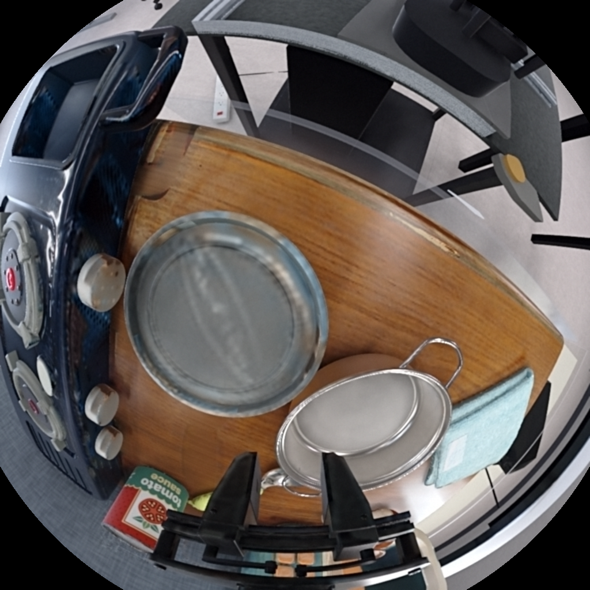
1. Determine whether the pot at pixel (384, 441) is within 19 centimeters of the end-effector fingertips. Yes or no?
yes
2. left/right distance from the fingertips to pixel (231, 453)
Probably 4.6 centimeters to the left.
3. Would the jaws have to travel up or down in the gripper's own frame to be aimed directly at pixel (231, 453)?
For pointing at pixel (231, 453), the required vertical shift in the gripper's frame is down.
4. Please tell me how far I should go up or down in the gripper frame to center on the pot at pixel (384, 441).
It's 2.9 centimeters down in the gripper's frame.
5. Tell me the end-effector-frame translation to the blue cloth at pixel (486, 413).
You'd move 15.0 centimeters to the right, 1.2 centimeters down and 2.1 centimeters forward.
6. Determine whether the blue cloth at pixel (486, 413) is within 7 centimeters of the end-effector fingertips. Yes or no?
no
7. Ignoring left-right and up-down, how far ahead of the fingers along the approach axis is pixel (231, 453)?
3.9 centimeters more.
